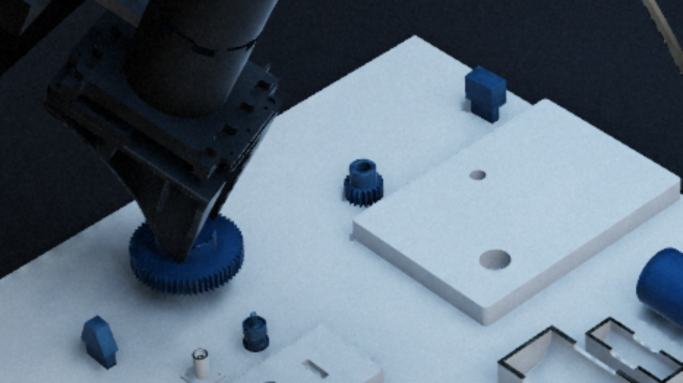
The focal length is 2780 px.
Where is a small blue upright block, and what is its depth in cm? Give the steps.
Pixel: (107, 345)
Endpoints: (90, 320), (109, 368)
Size in pixels = √((109 − 90)² + (368 − 320)²) = 52 px
Physical size ≈ 2.8 cm
Depth = focal length × physical size ÷ size in pixels = 2780 × 2.8 ÷ 52 = 149.7 cm
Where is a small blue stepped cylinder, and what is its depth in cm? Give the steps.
Pixel: (258, 336)
Endpoints: (255, 314), (255, 351)
Size in pixels = 351 − 314 = 37 px
Physical size ≈ 2.1 cm
Depth = focal length × physical size ÷ size in pixels = 2780 × 2.1 ÷ 37 = 157.8 cm
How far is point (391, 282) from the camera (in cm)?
150.4
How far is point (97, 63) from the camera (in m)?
1.406
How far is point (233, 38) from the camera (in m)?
1.357
